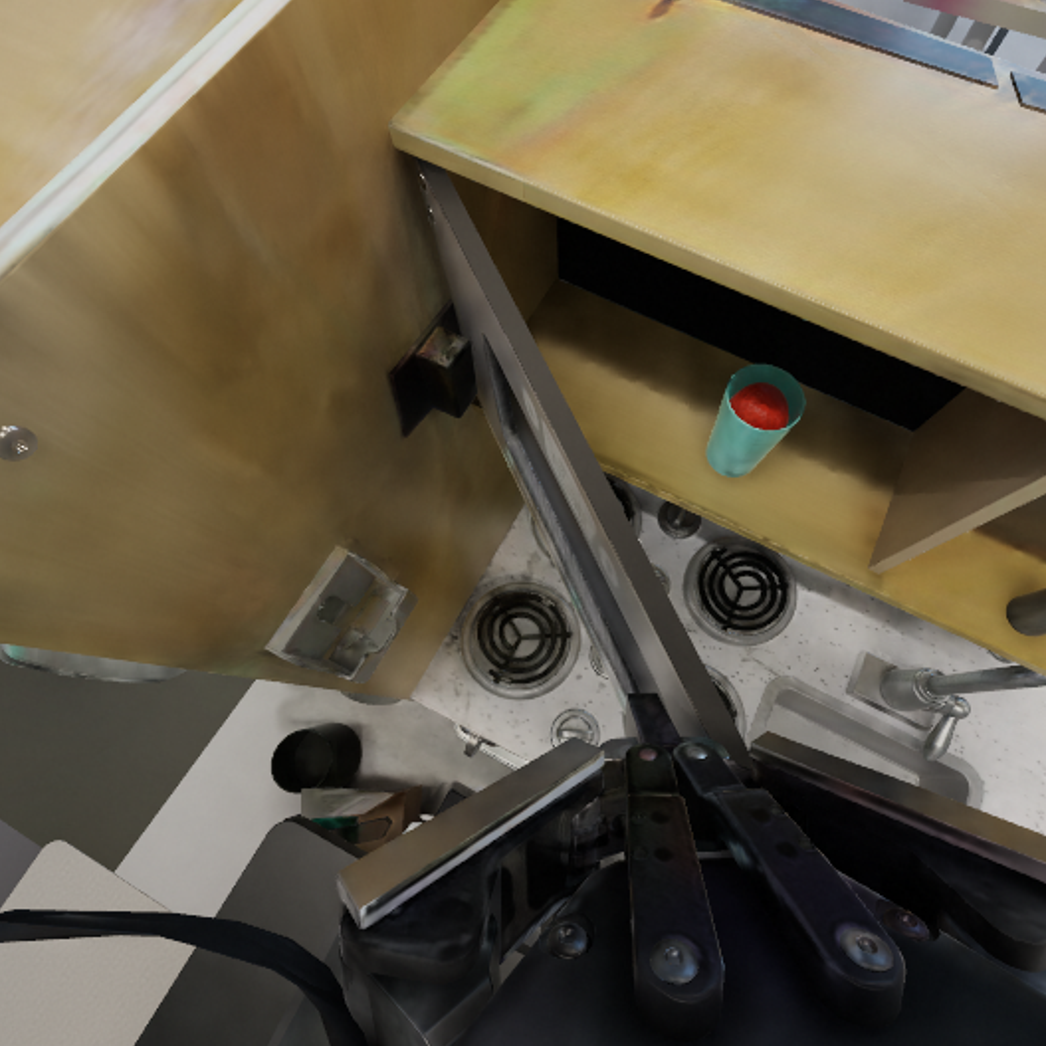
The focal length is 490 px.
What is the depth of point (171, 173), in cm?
13.8
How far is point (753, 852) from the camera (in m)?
0.080
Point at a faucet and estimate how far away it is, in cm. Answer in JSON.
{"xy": [1023, 674], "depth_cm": 39.4}
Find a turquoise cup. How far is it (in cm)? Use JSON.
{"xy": [728, 460], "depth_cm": 33.2}
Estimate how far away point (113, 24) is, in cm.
17.4
